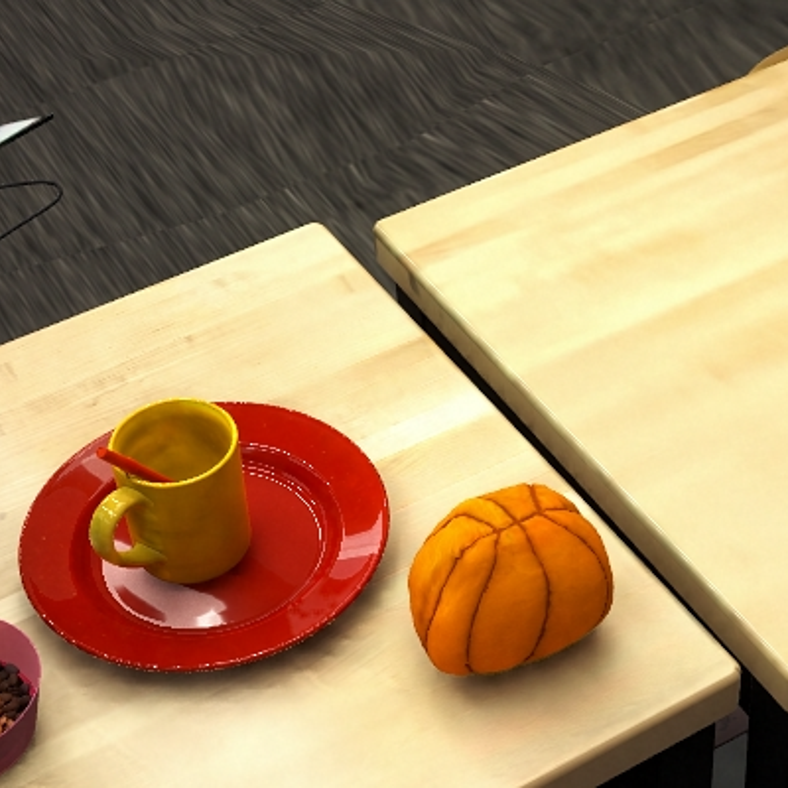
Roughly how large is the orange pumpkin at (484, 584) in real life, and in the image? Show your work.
Physical span: about 13.3 cm
Endpoints: (408, 610), (604, 545)
Span in the image = sqrt((604 - 408)^2 + (610 - 545)^2) = 206 px
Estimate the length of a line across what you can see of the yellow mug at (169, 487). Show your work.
Physical span: about 12.7 cm
Endpoints: (169, 397), (169, 582)
Span in the image = 582 - 397 = 185 px
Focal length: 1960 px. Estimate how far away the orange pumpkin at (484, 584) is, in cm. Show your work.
Distance from the camera = focal length * physical span / span in the image = 1960 * 13.3 / 206 = 126.5 cm
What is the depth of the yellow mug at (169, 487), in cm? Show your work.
Distance from the camera = focal length * physical span / span in the image = 1960 * 12.7 / 185 = 134.6 cm
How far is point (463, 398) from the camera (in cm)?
149.7
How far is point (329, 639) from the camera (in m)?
1.324
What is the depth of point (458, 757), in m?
1.246
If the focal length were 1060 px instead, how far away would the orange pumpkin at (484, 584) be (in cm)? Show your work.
Distance from the camera = focal length * physical span / span in the image = 1060 * 13.3 / 206 = 68.4 cm
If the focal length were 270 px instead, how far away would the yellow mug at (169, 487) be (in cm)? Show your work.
Distance from the camera = focal length * physical span / span in the image = 270 * 12.7 / 185 = 18.5 cm
